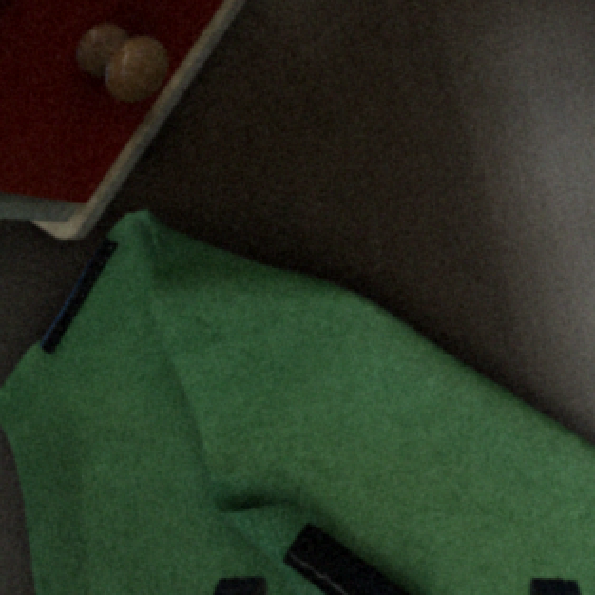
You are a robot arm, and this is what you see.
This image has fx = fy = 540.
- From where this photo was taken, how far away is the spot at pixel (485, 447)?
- Maybe 0.207 meters.
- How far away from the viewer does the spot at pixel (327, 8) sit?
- The spot at pixel (327, 8) sits about 0.217 meters away.
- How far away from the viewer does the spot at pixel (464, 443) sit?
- That's 0.209 meters.
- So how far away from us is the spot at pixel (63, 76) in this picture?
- It's 0.181 meters away.
